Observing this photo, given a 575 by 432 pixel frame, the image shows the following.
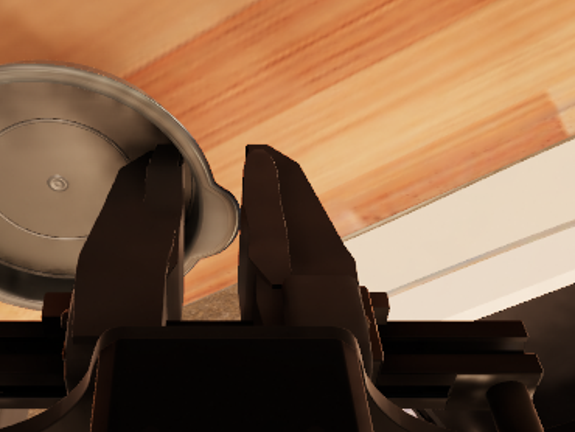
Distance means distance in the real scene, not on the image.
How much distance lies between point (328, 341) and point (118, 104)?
0.243ft

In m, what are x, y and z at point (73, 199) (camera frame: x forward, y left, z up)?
(0.156, 0.044, 0.003)

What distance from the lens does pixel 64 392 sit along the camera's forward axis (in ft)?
0.40

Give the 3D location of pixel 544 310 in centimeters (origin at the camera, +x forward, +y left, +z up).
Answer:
(32.3, -10.0, -3.6)

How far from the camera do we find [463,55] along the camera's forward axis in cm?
18.3

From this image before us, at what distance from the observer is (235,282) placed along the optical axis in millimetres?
231

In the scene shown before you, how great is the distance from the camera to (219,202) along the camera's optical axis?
5.89 inches

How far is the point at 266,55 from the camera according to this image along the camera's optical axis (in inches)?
6.99

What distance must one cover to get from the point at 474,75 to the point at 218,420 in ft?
0.43

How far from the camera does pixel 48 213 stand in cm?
15.8

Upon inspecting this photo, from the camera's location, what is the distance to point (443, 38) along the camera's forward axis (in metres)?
0.18

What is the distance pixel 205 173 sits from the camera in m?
0.14

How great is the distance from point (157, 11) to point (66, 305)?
0.08m

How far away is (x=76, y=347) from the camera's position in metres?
0.11

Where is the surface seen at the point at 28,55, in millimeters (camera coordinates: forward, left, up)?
(171, 60, 37)

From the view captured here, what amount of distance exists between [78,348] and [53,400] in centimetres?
1.5

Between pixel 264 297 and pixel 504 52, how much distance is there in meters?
0.10
